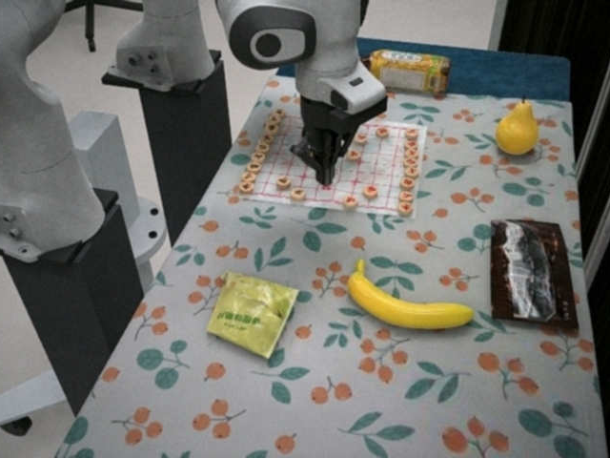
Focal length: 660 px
Prompt: Hey, which is nearer the camera, the tea drink bottle @ (381, 61) or the dark brown snack packet @ (521, 243)?
Response: the dark brown snack packet

Prompt: I'm trying to tell which is farther from the camera, the yellow pear @ (511, 131) or the yellow banana @ (441, 319).
Response: the yellow pear

Prompt: How far does the camera sit from the green snack bag @ (238, 314)?
Response: around 89.1 centimeters

Prompt: how far apart the yellow pear @ (511, 131) and the green snack bag @ (238, 314)
Response: around 58.7 centimeters

Prompt: Kindly provide the distance between the point at (389, 202) and the dark brown snack packet @ (521, 243).
Response: around 22.0 centimeters

